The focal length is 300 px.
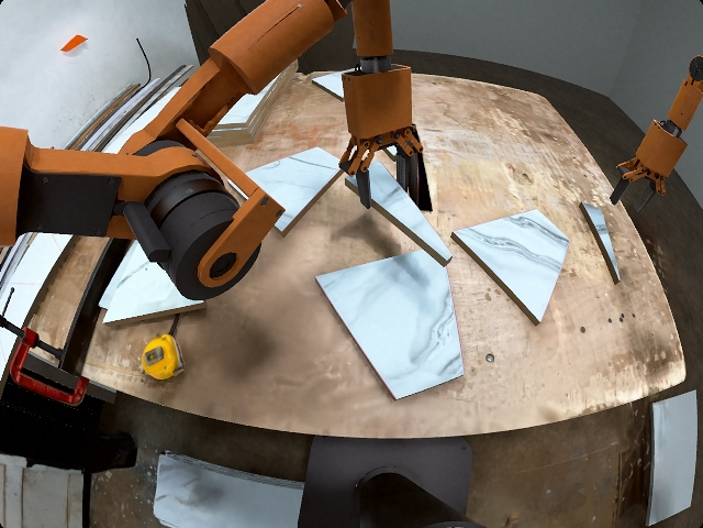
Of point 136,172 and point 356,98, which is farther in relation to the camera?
point 356,98

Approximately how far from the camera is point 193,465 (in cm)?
85.8

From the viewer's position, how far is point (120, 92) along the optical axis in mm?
1010

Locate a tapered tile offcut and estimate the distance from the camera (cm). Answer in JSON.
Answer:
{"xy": [425, 234], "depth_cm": 39.5}

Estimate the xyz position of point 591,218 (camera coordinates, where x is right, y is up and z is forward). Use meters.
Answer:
(0.543, 0.103, 0.525)

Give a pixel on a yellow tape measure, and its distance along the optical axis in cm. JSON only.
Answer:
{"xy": [169, 356], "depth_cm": 37.1}

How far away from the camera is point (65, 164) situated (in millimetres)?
95

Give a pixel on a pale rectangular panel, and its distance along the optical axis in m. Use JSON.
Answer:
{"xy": [655, 410], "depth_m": 0.928}

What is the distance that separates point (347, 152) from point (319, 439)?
0.75 meters

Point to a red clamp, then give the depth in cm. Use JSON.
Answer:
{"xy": [32, 339], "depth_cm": 27.7}

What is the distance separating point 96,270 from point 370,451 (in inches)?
31.70

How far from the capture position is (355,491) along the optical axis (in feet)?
2.15

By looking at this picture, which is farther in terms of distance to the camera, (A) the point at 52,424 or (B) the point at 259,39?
(A) the point at 52,424

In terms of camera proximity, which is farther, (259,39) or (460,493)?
(460,493)

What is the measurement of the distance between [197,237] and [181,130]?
0.340 ft

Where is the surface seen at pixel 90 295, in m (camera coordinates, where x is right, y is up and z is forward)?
(-0.490, -0.059, 0.414)

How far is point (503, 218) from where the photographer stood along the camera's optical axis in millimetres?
521

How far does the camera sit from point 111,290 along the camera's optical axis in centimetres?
44.8

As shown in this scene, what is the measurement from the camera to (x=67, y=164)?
0.316 feet

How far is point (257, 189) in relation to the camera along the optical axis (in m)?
0.15

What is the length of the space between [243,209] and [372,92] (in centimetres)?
25.1

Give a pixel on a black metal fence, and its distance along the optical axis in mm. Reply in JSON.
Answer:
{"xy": [74, 349], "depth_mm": 359}
